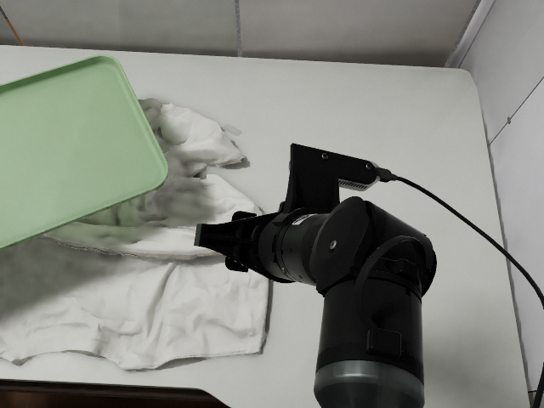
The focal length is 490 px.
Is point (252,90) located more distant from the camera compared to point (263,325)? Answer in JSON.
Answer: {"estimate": true}
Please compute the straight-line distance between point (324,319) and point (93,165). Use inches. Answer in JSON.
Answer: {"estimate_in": 20.0}
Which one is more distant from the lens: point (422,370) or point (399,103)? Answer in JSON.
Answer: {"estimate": "point (399,103)"}
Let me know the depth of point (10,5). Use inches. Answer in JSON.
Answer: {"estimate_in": 32.7}
